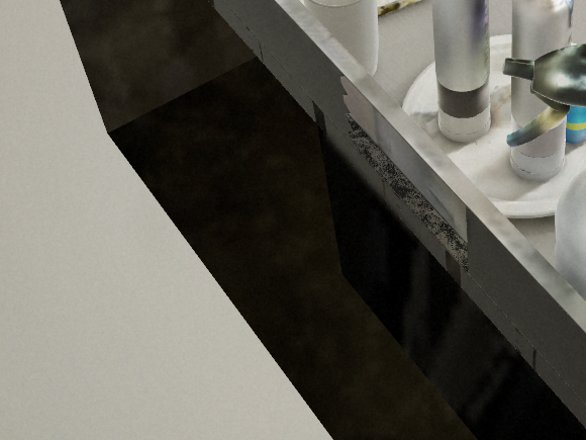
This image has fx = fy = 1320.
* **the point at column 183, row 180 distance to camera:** 8.1 feet.
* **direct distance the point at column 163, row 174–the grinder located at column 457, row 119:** 4.3 feet.
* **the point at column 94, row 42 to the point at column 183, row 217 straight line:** 1.2 feet.
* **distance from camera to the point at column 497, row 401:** 5.8 feet.
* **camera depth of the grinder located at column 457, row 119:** 4.0 feet.
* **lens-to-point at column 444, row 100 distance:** 4.0 feet.
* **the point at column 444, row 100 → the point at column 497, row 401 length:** 2.2 feet.
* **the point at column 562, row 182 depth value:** 3.9 feet.
